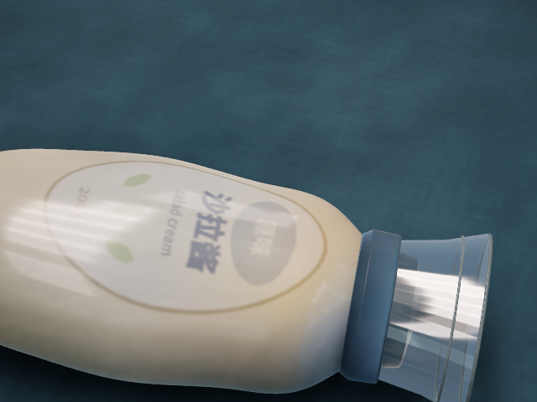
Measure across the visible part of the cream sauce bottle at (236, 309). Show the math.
Actual size ≈ 6.0 cm
Edge pixels: (230, 389), (248, 179)
Size in the image = √((248 - 230)² + (389 - 179)²) = 211 px
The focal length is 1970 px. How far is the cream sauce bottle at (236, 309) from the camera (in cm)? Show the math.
Distance = focal length · actual size / size in the image = 1970 · 6.0 / 211 = 56.0 cm
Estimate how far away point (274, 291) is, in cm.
53.8
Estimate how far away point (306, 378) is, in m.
0.55
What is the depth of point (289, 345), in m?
0.54
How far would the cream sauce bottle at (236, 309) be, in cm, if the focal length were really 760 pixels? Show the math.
Distance = focal length · actual size / size in the image = 760 · 6.0 / 211 = 21.6 cm
